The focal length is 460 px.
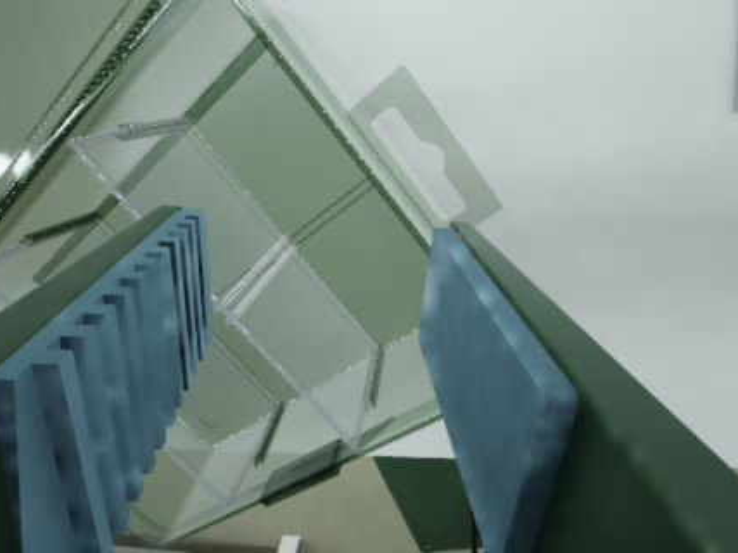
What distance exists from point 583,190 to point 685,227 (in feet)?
0.107

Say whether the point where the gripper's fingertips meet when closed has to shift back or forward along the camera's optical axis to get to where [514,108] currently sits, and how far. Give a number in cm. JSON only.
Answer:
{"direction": "forward", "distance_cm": 5.4}

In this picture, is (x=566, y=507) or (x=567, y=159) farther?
(x=567, y=159)

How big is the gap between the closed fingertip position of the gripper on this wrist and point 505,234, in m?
0.090

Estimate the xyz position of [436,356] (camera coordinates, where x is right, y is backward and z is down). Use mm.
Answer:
(11, -73, 13)

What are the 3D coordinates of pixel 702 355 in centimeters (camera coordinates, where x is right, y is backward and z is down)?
(11.4, -15.9, 2.7)

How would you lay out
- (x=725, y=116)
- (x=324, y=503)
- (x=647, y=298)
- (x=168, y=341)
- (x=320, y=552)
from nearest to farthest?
(x=168, y=341)
(x=725, y=116)
(x=647, y=298)
(x=324, y=503)
(x=320, y=552)

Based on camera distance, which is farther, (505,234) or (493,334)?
(505,234)

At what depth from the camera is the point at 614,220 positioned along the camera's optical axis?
0.144m

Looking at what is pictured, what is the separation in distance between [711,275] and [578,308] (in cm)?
4.0

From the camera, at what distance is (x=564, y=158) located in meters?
0.139

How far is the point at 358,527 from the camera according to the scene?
1.384m

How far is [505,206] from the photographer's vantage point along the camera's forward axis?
5.83 inches

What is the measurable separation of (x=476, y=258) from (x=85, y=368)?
0.048 m

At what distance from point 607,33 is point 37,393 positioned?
0.146 meters

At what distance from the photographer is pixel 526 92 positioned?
0.437 ft

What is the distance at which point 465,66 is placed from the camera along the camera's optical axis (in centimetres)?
13.3

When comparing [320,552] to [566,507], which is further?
[320,552]

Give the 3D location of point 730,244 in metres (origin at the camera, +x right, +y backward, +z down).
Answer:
(0.110, -0.142, -0.010)

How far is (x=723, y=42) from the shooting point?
120 millimetres

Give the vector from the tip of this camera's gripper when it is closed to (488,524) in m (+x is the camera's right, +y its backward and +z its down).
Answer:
(0.022, 0.033, 0.025)

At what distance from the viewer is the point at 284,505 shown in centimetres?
139.8

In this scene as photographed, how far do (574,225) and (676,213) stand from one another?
0.029 meters

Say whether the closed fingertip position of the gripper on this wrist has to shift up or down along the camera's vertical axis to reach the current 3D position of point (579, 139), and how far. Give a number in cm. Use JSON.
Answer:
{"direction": "up", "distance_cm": 4.1}

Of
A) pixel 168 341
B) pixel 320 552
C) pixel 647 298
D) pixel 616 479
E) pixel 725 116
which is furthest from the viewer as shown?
pixel 320 552

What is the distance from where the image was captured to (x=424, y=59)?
13.4 cm

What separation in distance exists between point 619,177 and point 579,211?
0.047 ft
